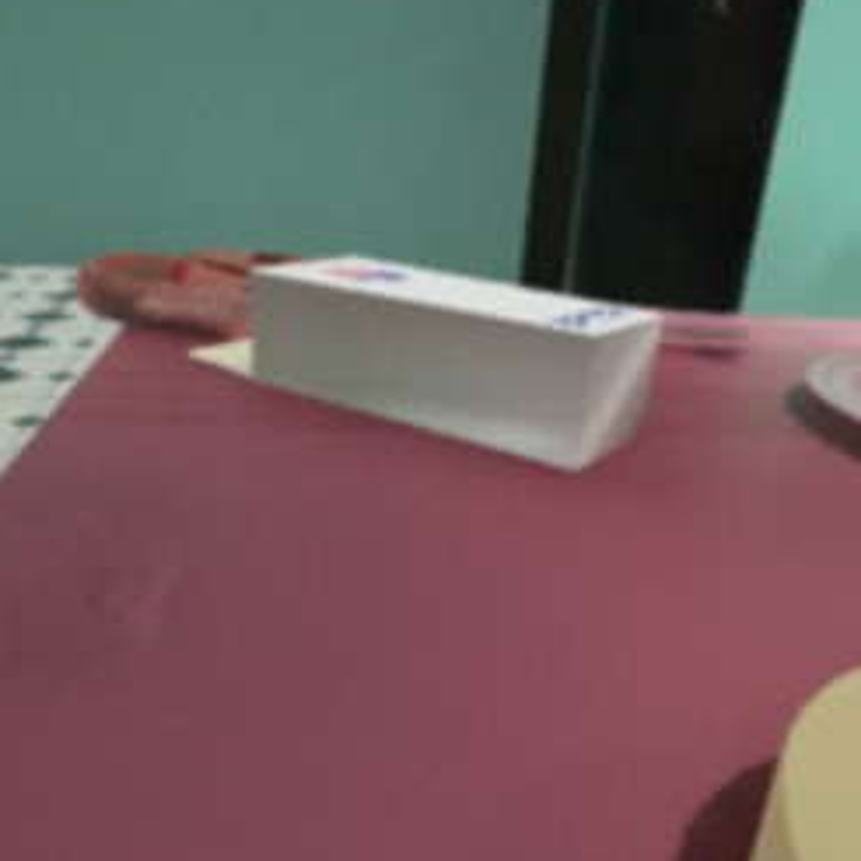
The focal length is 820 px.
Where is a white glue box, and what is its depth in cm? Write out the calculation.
Location: (390, 320)
Edges: (252, 323), (646, 397)
Span in the image = √((646 − 252)² + (397 − 323)²) = 401 px
Actual span ≈ 10.8 cm
Depth = focal length × actual span ÷ span in the image = 820 × 10.8 ÷ 401 = 22.1 cm
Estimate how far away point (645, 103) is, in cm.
52.9
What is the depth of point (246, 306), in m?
0.28
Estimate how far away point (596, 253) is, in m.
0.58
